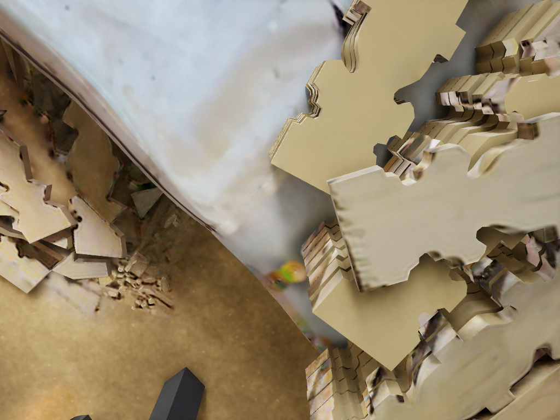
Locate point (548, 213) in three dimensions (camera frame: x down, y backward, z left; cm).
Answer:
(0.2, -21.2, -14.1)

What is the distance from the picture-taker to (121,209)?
0.506 meters

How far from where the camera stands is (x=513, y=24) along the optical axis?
256 millimetres

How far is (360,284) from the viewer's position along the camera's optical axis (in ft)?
0.728

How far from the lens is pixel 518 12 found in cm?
26.2

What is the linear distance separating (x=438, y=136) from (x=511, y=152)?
0.067 meters

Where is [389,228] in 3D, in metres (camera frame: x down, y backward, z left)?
(0.010, -0.214, -0.058)

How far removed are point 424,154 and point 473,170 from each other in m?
0.028

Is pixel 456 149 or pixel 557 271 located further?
pixel 557 271

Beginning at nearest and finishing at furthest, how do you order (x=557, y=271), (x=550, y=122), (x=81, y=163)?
(x=550, y=122) < (x=557, y=271) < (x=81, y=163)

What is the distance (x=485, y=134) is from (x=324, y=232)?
5.06 inches

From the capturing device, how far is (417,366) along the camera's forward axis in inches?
10.49

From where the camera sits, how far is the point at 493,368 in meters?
0.252

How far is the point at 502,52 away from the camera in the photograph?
260 millimetres

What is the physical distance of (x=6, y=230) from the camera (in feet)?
1.772

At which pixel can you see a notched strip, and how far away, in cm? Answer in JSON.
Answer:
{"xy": [372, 199], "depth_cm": 21.0}

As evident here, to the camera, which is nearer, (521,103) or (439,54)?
(521,103)

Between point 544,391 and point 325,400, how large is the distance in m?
0.146
